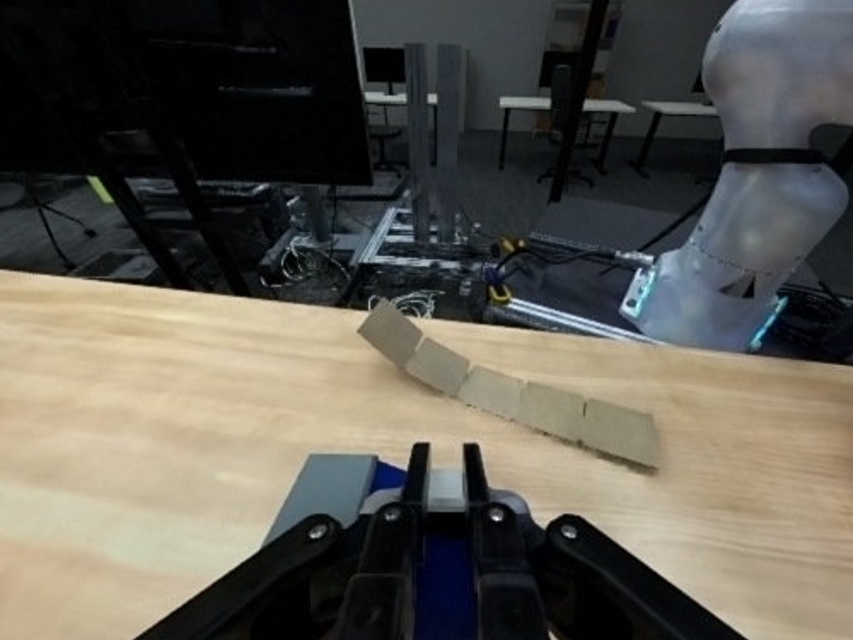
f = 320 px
side-to-side offset of the brown paper @ (555,413) from fingertips
I need it in centimetres. Tell me briefly.
9 centimetres right, roughly.

The brown paper @ (555,413): how far in front of the fingers, along the direction the hand points? I need it in centimetres. Tell me briefly.
Around 12 centimetres forward.

